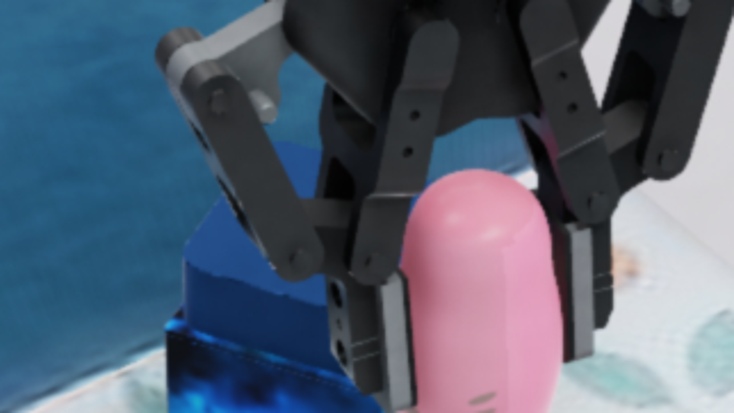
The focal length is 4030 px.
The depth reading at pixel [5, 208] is 1.156 m.
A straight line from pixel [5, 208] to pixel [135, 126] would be 0.052 m long.
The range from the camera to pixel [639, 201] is 1.159 m.
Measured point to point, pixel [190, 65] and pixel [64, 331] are 0.258 m apart.
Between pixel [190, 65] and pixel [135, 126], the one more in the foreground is pixel [190, 65].
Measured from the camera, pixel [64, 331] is 1.115 m away.
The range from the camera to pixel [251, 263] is 1.042 m.
